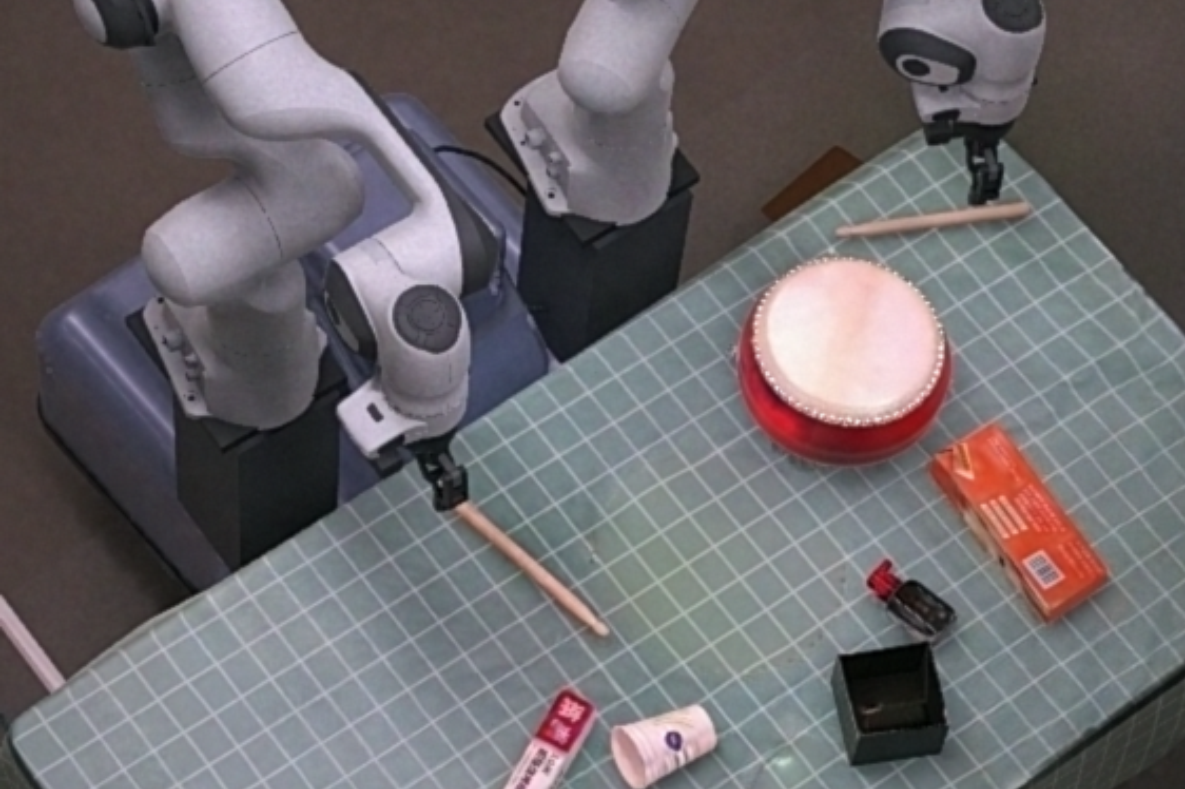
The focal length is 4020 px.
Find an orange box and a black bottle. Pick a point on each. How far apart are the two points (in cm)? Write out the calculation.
Orange box: at (1019, 520), depth ≈ 455.0 cm
Black bottle: at (924, 625), depth ≈ 448.2 cm
Gap in the image plane ≈ 16.3 cm
Depth gap = 455.0 − 448.2 = 6.8 cm
Total distance = √(gap in the image plane² + depth gap²) = √(16.3² + 6.8²) = 17.7 cm
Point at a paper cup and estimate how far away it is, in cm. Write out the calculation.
Position in the image: (694, 735)
Opposite edges: (617, 765), (706, 713)
Apparent size = √((706 − 617)² + (765 − 713)²) = 103 px
True size ≈ 11.4 cm
Distance = focal length × true size ÷ apparent size = 4020 × 11.4 ÷ 103 = 444.9 cm
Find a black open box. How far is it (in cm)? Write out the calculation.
Position in the image: (888, 693)
Opposite edges: (881, 648), (899, 759)
Apparent size = √((899 − 881)² + (759 − 648)²) = 112 px
True size ≈ 12.4 cm
Distance = focal length × true size ÷ apparent size = 4020 × 12.4 ÷ 112 = 445.1 cm
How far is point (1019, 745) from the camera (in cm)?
446.9
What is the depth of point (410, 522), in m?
4.527
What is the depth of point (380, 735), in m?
4.406
